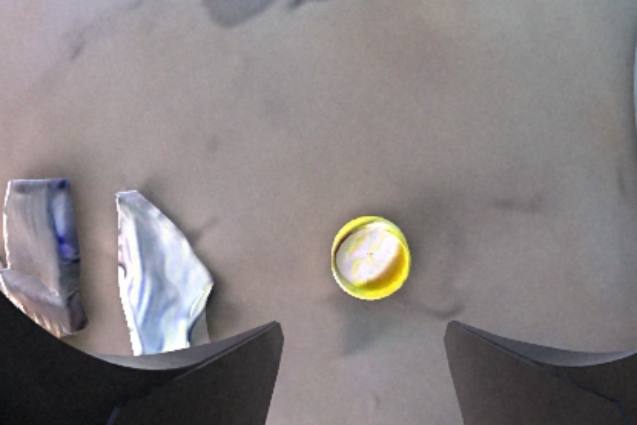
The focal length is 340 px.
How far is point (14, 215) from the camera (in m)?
0.159
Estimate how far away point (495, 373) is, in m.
0.073
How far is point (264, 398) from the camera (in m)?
0.093
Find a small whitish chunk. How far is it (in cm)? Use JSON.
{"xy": [158, 309], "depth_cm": 16.7}
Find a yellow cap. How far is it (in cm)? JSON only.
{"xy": [373, 252], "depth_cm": 17.0}
